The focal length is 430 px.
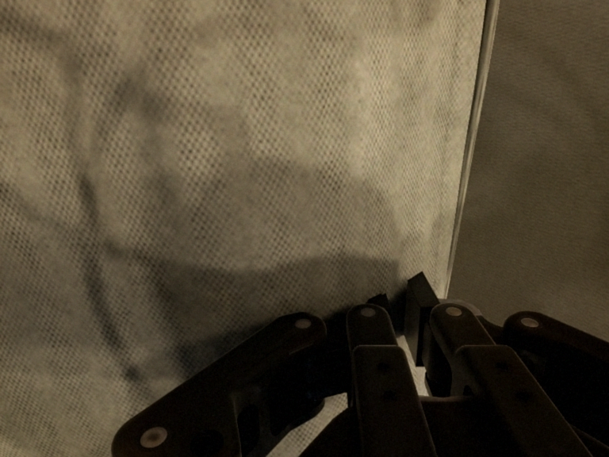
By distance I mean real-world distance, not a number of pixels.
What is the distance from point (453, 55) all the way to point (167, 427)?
0.409 feet

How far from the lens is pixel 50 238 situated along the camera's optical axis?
11.0 centimetres

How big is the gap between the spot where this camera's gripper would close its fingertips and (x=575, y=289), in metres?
0.286

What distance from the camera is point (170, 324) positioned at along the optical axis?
0.396ft

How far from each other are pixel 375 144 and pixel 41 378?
4.67 inches

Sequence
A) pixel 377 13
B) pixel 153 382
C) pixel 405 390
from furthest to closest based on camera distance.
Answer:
1. pixel 153 382
2. pixel 377 13
3. pixel 405 390

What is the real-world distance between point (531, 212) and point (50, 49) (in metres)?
0.401

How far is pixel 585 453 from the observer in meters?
0.071

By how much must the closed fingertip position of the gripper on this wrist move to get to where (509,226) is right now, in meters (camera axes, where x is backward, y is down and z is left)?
(-0.252, -0.023, -0.167)

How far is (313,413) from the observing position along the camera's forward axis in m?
0.118

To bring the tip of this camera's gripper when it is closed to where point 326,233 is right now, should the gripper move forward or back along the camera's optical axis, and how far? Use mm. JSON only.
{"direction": "back", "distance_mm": 52}

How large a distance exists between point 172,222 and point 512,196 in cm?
38.4

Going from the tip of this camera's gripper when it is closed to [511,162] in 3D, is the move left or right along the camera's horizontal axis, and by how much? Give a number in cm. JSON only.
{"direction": "right", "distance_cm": 16.3}

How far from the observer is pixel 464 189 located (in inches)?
6.29

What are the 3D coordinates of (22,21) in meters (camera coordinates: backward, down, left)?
(-0.090, -0.043, 0.058)

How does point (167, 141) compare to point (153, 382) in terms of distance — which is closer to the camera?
point (167, 141)

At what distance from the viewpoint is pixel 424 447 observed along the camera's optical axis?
7.2 centimetres

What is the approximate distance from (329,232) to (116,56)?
0.065 meters

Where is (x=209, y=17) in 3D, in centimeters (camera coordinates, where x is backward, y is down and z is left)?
(-9.2, -4.5, 2.0)

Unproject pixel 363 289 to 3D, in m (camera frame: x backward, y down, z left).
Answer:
(-0.131, 0.019, -0.018)

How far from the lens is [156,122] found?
3.73 inches

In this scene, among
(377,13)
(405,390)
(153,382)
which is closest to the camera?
(405,390)

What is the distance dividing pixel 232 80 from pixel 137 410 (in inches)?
4.03

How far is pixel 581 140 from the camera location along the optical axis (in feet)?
1.131

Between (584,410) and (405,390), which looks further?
(584,410)

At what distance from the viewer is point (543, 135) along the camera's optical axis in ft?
1.224
